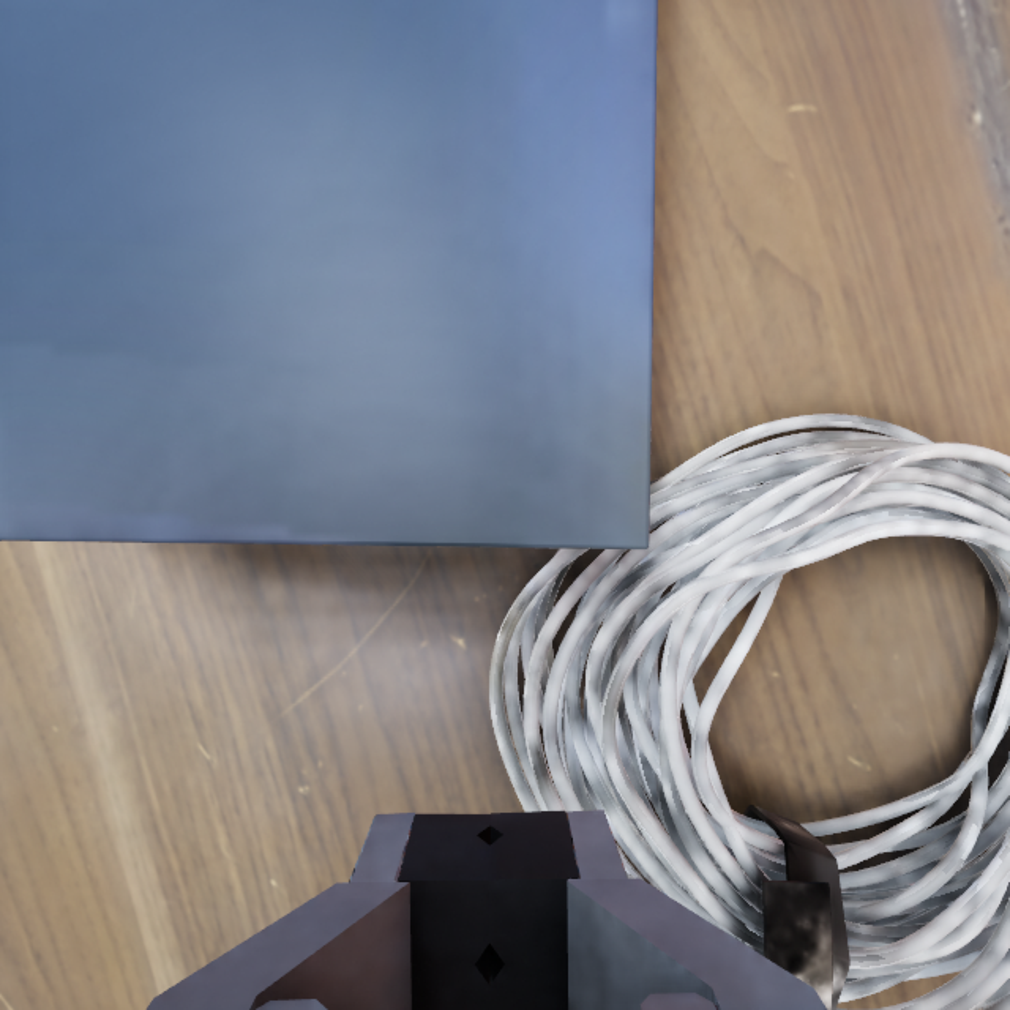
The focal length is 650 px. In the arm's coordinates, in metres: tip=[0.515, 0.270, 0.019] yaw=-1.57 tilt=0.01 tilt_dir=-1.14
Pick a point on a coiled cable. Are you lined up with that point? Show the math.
Coiled cable: at (917, 493)
Where the gripper would land: (494, 657)
Offset right in the picture ≈ 0.116 m
Offset up in the picture ≈ 0.048 m
Picture right, in the arm's axes = (cos(yaw), sin(yaw)) = (cos(-1.57), sin(-1.57)) = (0.001, -1.000)
Picture up, in the arm's axes = (-sin(yaw), cos(yaw)) = (1.000, 0.001)
Move = offset right * picture right + offset up * picture up = 0.116 * (0.001, -1.000) + 0.048 * (1.000, 0.001) = (0.048, -0.116) m
New position = tip + move = (0.515, 0.270) + (0.048, -0.116) = (0.563, 0.154) m
Distance to move = sqrt(0.048^2 + (-0.116)^2) = 0.126 m
Lined up (within 0.02 m)? 0.126 >= 0.02, so no
